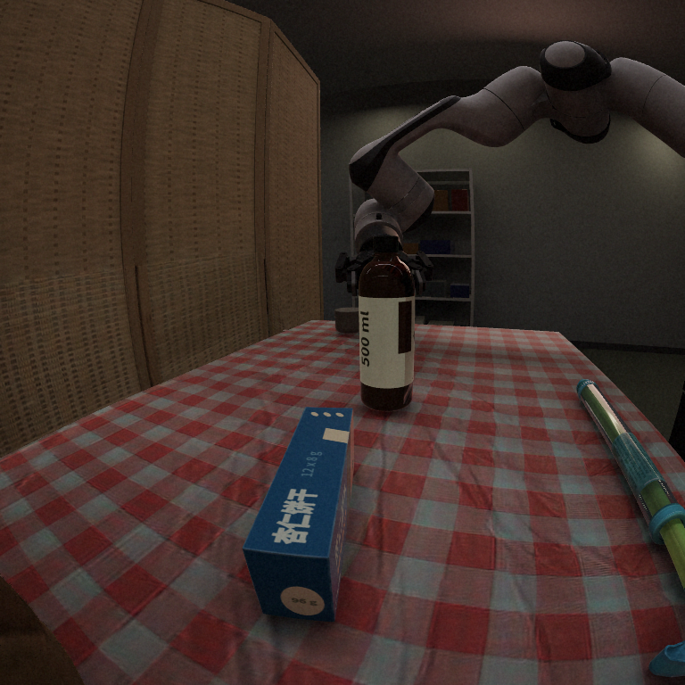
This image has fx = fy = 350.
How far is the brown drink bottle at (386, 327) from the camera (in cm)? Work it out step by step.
True span ≈ 18.0 cm
Opposite edges: (386, 252), (386, 411)
Apparent span = 411 - 252 = 159 px
Depth = focal length × true span / apparent span = 350 × 18.0 / 159 = 39.6 cm
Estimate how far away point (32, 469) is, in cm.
24.9
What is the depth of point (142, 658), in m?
0.106
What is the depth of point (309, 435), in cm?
23.9
